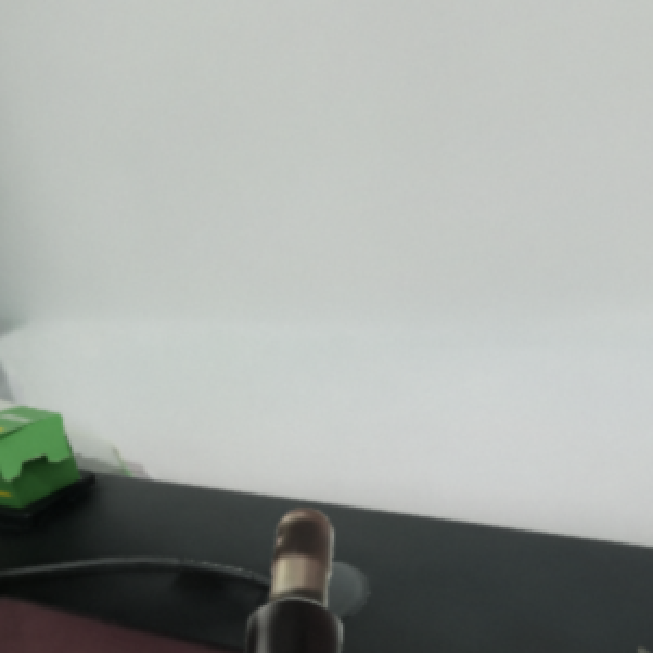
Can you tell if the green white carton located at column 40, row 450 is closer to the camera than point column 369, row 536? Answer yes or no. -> no
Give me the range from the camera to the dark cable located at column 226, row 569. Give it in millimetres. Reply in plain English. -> The dark cable located at column 226, row 569 sits about 307 mm away.
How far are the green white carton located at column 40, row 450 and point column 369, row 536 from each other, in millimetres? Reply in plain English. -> It comes to 232 mm.
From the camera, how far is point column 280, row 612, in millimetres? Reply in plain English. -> Estimated at 87 mm.
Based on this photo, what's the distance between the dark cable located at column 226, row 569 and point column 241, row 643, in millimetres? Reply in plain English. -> Somewhere around 49 mm.
